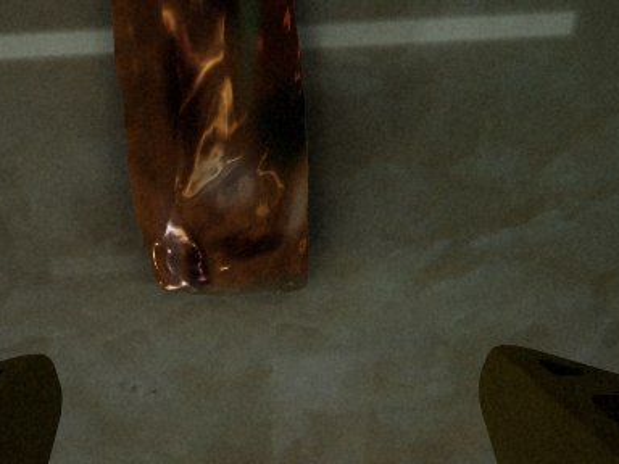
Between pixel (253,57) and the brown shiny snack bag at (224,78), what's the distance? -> 1.0 cm
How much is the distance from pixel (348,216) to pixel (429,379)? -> 8.8 cm
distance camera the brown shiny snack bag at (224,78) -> 13.0 cm
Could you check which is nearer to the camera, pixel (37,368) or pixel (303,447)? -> pixel (37,368)
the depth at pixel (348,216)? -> 18.5 cm
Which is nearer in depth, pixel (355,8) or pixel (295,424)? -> pixel (355,8)
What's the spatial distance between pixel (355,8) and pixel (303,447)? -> 18.5 cm
